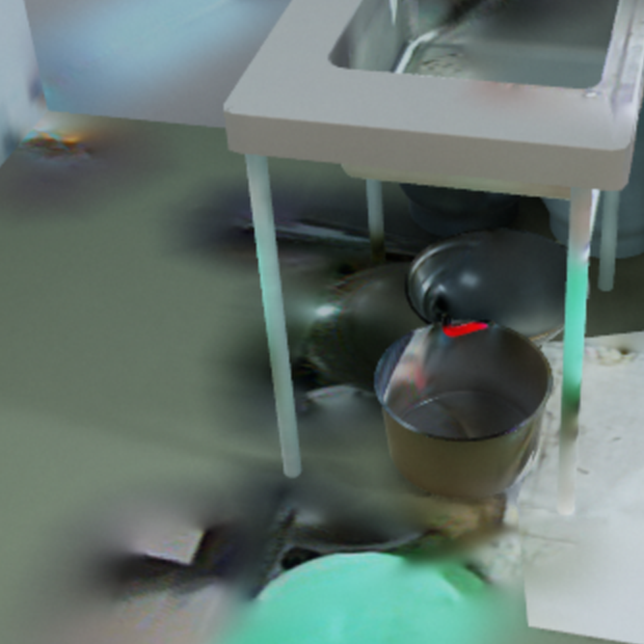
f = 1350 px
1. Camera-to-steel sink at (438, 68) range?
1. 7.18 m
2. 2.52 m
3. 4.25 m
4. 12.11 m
2. 2.52 m
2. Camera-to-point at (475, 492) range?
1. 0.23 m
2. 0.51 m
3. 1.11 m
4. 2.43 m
4. 2.43 m
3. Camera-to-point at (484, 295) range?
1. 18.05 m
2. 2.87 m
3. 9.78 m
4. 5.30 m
2. 2.87 m
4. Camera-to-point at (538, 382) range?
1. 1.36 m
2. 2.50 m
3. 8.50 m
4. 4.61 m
2. 2.50 m
